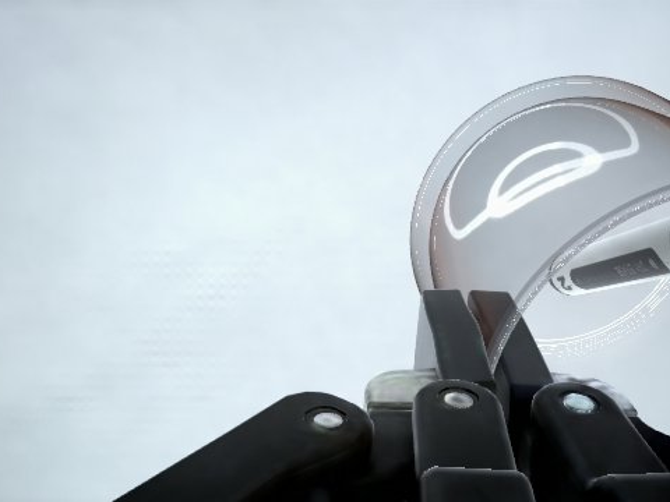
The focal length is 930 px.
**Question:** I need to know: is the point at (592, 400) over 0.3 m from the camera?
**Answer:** no

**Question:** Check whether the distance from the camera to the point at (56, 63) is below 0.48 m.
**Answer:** yes

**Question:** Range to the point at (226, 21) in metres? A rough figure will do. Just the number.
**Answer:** 0.25

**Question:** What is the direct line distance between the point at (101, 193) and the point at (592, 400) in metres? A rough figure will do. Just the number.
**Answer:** 0.18

